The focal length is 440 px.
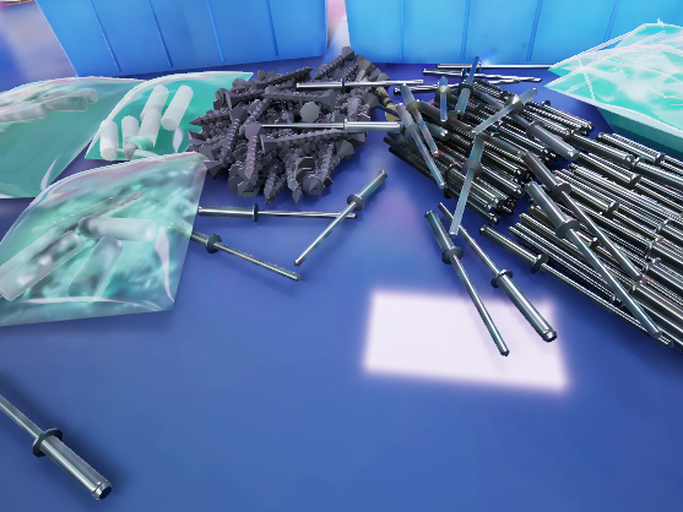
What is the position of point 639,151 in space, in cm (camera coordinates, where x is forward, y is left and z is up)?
(12.4, -8.3, 2.9)

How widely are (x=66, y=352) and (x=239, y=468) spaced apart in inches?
2.14

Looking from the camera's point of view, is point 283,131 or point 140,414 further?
point 283,131

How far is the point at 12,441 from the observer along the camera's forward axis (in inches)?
3.48

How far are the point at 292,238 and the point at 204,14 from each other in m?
0.14

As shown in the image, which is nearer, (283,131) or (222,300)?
(222,300)

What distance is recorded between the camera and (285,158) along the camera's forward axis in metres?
0.14

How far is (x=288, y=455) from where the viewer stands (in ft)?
0.27

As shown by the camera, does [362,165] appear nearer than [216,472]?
No

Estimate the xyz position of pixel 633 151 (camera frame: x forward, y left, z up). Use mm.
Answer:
(125, -82, 29)

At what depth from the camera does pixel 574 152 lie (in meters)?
0.12

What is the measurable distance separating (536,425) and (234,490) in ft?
0.19

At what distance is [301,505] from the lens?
7.6 cm

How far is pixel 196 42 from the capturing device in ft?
0.70

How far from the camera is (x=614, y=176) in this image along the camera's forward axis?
0.387ft

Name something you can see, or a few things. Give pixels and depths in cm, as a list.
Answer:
- metal fastener (435, 227): 11.8 cm
- screw (238, 115): 15.1 cm
- green bag (55, 274): 10.8 cm
- rivet (651, 174): 11.6 cm

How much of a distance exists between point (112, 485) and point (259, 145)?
0.10 meters

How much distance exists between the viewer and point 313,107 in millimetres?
147
